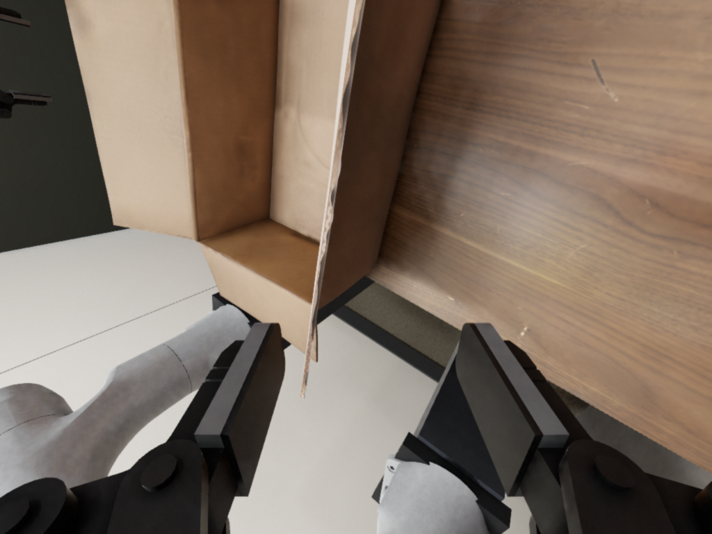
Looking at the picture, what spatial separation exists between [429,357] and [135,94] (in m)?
1.505

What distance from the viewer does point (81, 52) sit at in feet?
0.935

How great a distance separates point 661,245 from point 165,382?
2.174 feet

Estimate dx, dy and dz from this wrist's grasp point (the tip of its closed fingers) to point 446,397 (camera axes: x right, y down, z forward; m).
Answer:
(0.169, 0.224, 0.451)

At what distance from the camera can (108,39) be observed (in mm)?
279

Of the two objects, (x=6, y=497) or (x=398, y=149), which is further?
(x=398, y=149)

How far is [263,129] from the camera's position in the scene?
1.298 feet

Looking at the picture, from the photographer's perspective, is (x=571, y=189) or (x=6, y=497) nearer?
(x=6, y=497)

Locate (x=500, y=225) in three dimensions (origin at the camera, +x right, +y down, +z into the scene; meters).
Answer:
(0.152, -0.043, 0.295)

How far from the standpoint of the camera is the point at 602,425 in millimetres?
987

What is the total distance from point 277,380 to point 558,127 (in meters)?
0.300

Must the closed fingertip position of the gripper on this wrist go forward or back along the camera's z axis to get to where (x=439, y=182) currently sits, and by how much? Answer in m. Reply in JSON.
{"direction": "forward", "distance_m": 0.225}

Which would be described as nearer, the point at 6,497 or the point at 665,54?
the point at 6,497

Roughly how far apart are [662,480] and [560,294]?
282 mm

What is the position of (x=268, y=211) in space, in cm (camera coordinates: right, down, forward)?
(-14.7, -9.2, 47.0)

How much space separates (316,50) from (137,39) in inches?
7.12

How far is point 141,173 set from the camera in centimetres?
34.1

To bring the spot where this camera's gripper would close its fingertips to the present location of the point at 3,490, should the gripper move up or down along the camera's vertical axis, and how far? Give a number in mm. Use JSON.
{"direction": "down", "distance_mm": 223}

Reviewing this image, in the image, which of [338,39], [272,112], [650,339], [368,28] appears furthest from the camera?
[272,112]

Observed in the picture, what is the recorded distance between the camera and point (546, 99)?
24.4cm

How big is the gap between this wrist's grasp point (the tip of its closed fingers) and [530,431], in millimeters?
45

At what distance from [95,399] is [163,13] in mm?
498

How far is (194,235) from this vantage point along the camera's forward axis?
378 mm

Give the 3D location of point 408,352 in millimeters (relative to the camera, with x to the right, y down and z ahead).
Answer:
(277, 450, 1487)

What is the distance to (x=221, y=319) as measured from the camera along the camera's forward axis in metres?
0.588

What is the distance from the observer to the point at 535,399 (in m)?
0.060

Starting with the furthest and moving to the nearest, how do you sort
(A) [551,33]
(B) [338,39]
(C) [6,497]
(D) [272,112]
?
(D) [272,112] → (B) [338,39] → (A) [551,33] → (C) [6,497]
